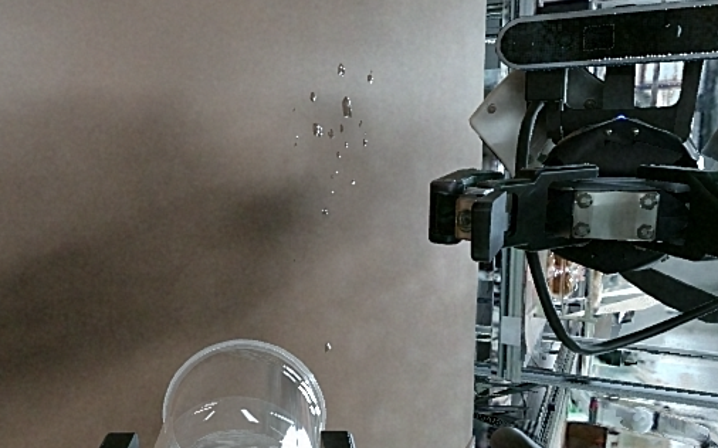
From the camera's point of view, which is nearer: pixel <90, 295> or pixel <588, 101>?
Pixel <90, 295>.

Judging from the image, how far is pixel <390, 136> from pixel <90, 295>?
51.9cm.

Which is closer: pixel <170, 333>, pixel <111, 23>?
Pixel <111, 23>.

How far is pixel <390, 136> from where the picture was taken?
80.9cm.

What distance separates pixel <688, 13> from the camera?
33.6cm.

